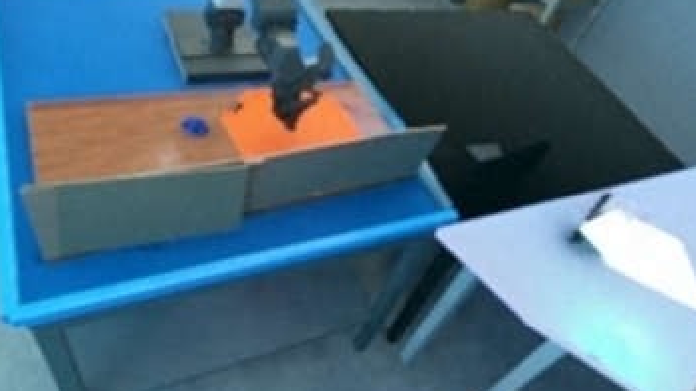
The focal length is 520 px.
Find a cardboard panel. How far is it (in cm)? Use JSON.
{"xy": [155, 213], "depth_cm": 85.6}
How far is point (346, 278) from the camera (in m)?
1.600
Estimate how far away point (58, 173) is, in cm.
95.1
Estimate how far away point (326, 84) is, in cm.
134.0
